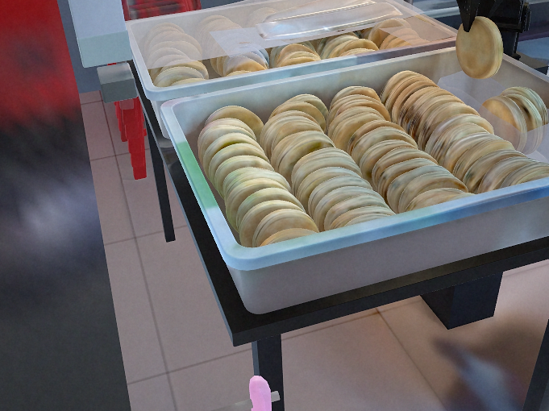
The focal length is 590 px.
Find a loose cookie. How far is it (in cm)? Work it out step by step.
Pixel: (488, 54)
Edges: (479, 16), (479, 78)
Apparent size = 78 - 16 = 62 px
Physical size ≈ 9.6 cm
Depth = focal length · physical size / apparent size = 590 · 9.6 / 62 = 91.4 cm
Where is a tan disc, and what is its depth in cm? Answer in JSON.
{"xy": [472, 185], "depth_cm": 76.6}
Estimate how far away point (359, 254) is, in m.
0.662
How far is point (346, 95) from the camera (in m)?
0.972
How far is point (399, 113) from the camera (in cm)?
95.9
